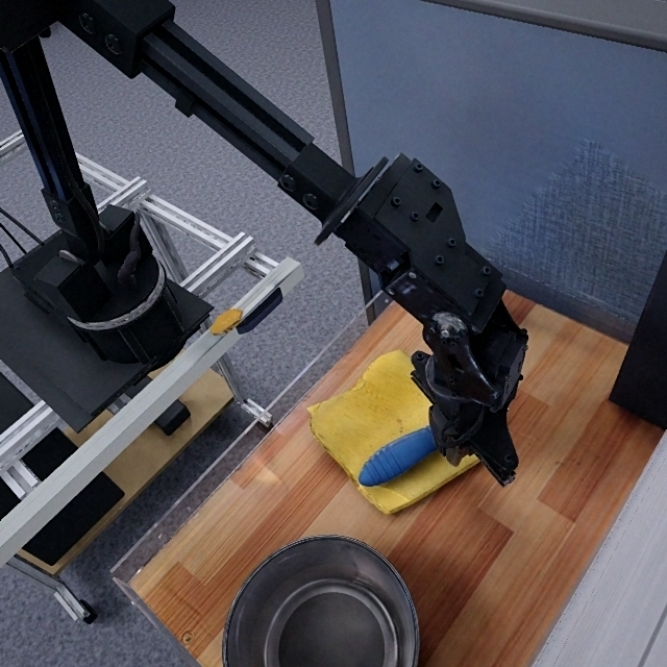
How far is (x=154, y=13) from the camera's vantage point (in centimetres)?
26.9

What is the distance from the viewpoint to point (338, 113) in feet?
1.987

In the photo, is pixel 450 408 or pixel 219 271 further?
pixel 219 271

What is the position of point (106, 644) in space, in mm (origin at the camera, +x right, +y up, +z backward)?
(-377, -517, -998)

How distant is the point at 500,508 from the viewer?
0.439 metres

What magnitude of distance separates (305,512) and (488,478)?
14.1 centimetres

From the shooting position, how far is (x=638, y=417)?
46.6 centimetres

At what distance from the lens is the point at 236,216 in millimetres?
1627

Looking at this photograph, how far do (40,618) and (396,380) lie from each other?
908mm

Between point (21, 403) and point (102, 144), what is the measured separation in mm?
1313

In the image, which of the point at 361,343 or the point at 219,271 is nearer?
the point at 361,343

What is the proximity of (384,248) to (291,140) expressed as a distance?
0.068 m

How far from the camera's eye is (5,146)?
85.2 centimetres

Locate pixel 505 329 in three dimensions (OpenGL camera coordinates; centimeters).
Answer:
(9.2, 0.2, -32.1)

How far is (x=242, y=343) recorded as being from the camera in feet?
4.434

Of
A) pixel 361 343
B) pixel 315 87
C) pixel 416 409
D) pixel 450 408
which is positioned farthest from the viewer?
pixel 315 87

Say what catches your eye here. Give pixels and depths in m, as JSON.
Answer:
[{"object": "fork", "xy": [420, 445], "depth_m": 0.450}]

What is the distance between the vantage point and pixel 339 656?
394 mm
